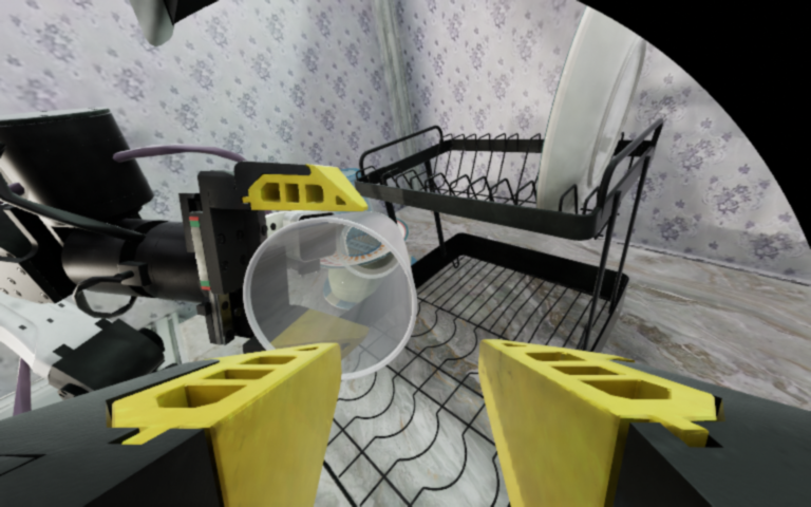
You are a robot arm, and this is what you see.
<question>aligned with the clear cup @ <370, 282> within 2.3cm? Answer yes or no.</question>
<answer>no</answer>
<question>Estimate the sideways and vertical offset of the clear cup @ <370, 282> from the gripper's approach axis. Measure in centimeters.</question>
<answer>left 3.3cm, down 3.5cm</answer>
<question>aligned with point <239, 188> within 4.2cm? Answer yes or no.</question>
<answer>no</answer>
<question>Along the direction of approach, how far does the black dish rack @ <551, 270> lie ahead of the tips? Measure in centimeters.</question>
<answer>36.6cm</answer>
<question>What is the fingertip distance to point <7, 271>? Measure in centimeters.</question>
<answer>28.5cm</answer>
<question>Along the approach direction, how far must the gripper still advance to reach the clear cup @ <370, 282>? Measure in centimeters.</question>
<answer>16.5cm</answer>
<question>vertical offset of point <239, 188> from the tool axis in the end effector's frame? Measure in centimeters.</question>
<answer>up 5.0cm</answer>
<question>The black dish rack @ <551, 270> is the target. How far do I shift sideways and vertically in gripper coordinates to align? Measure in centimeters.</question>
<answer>right 23.1cm, down 8.9cm</answer>
